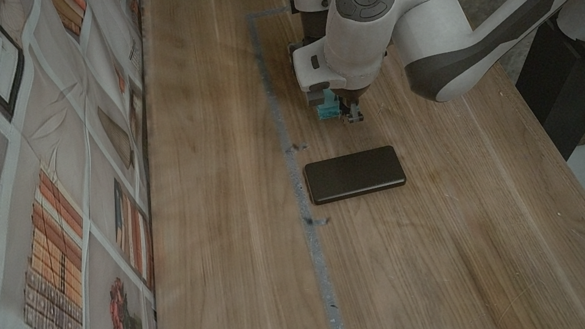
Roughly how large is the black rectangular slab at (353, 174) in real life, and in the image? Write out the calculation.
Real size ≈ 16.9 cm
Edge pixels: (308, 185), (401, 164)
Apparent size = √((401 − 308)² + (185 − 164)²) = 95 px
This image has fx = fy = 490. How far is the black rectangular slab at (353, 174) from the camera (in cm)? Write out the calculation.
Distance = focal length × real size / apparent size = 490 × 16.9 / 95 = 87.2 cm
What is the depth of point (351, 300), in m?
0.75
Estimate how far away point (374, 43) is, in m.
0.62
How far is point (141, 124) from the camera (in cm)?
107.4
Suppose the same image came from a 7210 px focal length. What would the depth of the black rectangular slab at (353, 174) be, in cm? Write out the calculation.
Distance = focal length × real size / apparent size = 7210 × 16.9 / 95 = 1282.6 cm
